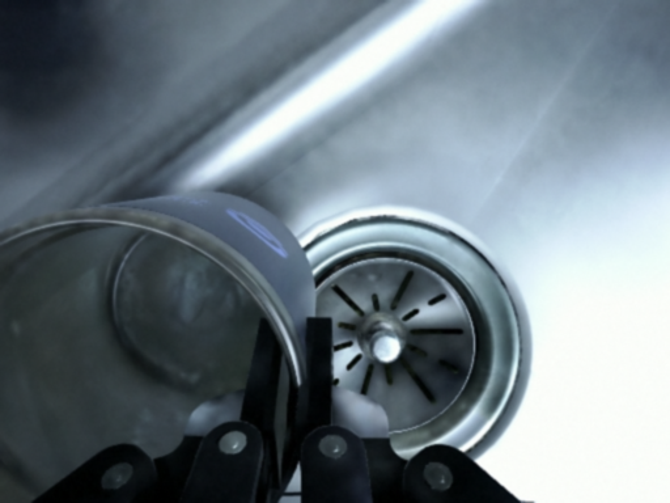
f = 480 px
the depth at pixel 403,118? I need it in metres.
Close to 0.202 metres.
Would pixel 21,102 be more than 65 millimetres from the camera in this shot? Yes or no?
Yes.
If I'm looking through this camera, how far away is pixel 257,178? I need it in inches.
Maybe 8.2 inches.
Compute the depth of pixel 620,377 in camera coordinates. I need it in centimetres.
About 20.4 centimetres.
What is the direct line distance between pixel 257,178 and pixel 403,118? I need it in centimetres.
That's roughly 6.7 centimetres.
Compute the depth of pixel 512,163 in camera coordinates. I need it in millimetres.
Around 202 millimetres.
